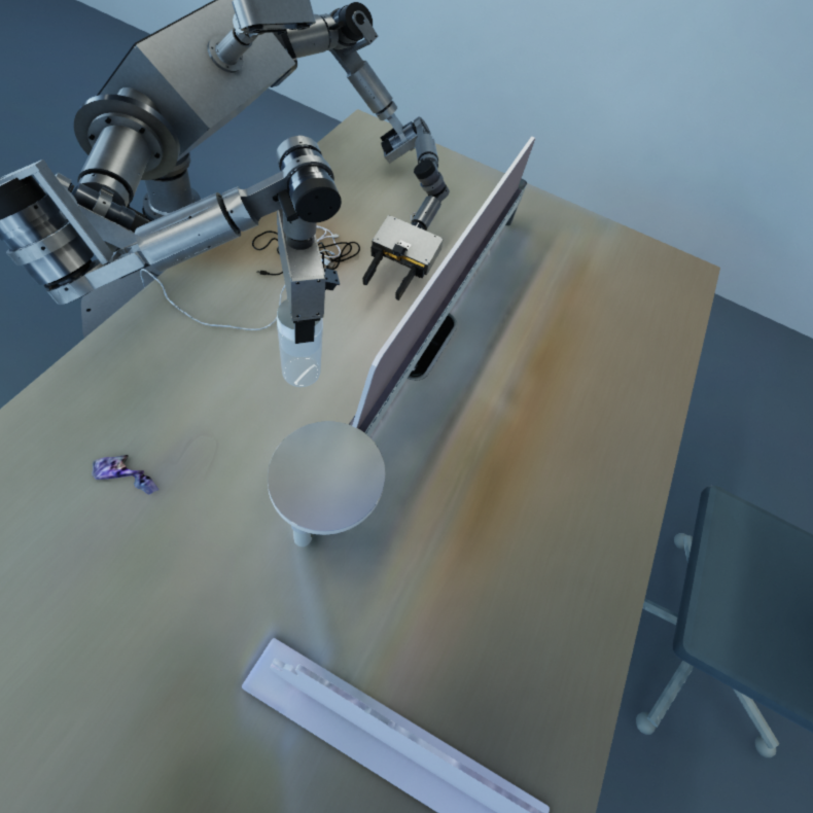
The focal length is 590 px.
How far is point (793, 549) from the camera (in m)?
1.49
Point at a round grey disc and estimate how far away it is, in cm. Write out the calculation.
Position in the image: (336, 472)
Edges: (267, 478), (384, 478)
Size in pixels = 384 - 267 = 117 px
True size ~ 18.5 cm
Depth = focal length * true size / size in pixels = 590 * 18.5 / 117 = 93.3 cm
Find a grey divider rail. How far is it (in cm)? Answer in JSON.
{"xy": [393, 385], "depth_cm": 109.1}
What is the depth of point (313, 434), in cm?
98.3
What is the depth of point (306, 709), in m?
0.87
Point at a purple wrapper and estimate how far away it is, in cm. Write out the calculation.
Position in the image: (117, 465)
Edges: (92, 461), (151, 478)
Size in pixels = sqrt((151 - 92)**2 + (478 - 461)**2) = 61 px
True size ~ 11.0 cm
Depth = focal length * true size / size in pixels = 590 * 11.0 / 61 = 106.4 cm
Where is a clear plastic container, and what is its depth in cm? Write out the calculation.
Position in the image: (298, 373)
Edges: (280, 354), (320, 356)
Size in pixels = sqrt((320 - 280)**2 + (356 - 354)**2) = 40 px
True size ~ 6.5 cm
Depth = focal length * true size / size in pixels = 590 * 6.5 / 40 = 95.9 cm
